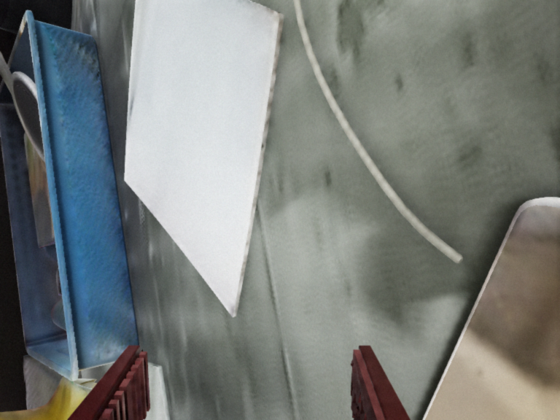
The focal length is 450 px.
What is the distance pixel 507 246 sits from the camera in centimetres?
13.7

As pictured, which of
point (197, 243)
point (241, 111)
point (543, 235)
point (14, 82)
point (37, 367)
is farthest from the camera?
point (37, 367)

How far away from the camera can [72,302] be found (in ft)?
1.277

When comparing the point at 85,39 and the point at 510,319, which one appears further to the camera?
the point at 85,39

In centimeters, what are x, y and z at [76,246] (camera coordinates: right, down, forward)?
(-18.1, 3.3, 39.9)

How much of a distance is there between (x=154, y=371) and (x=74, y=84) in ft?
0.899

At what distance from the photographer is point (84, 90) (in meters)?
0.430

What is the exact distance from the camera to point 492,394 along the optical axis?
14.5cm

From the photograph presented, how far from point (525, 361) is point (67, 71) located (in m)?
0.433

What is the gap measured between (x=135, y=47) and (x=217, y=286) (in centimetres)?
21.2

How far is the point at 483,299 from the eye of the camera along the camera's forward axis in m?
0.144

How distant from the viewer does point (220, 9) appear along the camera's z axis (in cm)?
26.7

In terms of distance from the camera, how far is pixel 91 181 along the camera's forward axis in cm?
41.8

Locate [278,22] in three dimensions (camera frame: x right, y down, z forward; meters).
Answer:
(-0.001, -0.095, 0.227)

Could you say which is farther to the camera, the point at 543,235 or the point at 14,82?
the point at 14,82

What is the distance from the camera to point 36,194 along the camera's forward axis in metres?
0.549
